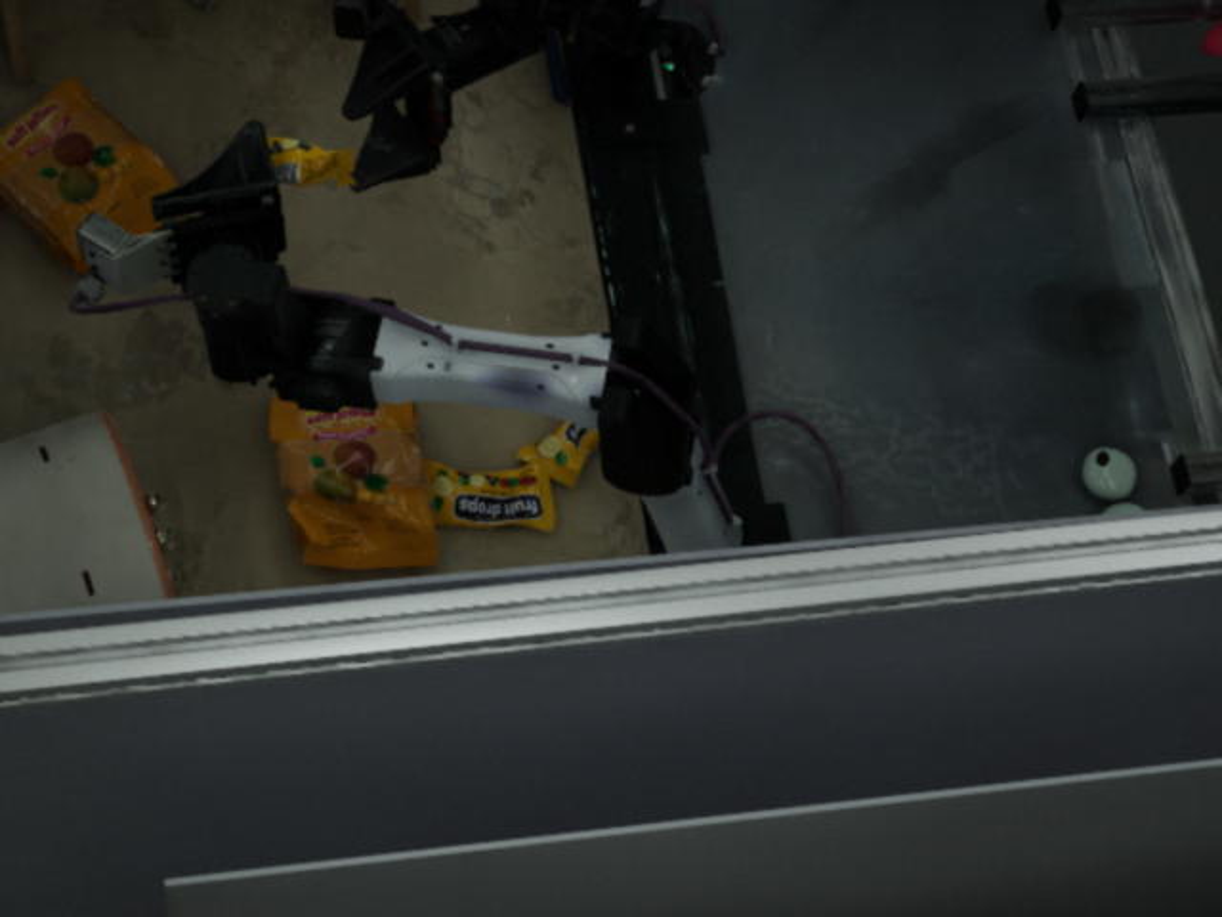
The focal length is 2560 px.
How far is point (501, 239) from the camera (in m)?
2.476
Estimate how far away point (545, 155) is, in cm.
252.3
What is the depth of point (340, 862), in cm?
126.4
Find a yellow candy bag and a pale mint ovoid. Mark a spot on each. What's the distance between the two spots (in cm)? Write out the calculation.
Yellow candy bag: pixel (566, 467), depth ≈ 235.7 cm
Pale mint ovoid: pixel (1117, 476), depth ≈ 241.4 cm
Gap in the image plane ≈ 52.0 cm
Depth gap = 241.4 − 235.7 = 5.7 cm
Straight-line distance = √(gap in the image plane² + depth gap²) = √(52.0² + 5.7²) = 52.3 cm
